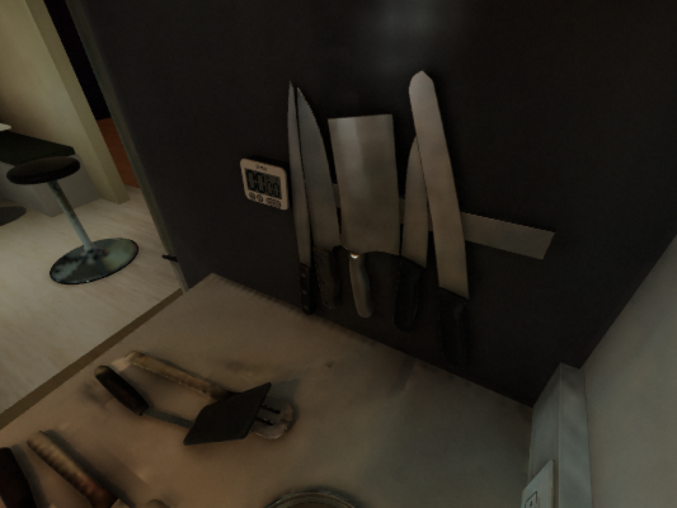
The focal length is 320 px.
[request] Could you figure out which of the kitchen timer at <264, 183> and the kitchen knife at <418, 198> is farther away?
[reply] kitchen timer
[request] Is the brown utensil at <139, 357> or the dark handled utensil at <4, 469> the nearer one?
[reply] dark handled utensil
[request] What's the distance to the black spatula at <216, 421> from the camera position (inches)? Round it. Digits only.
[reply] 16
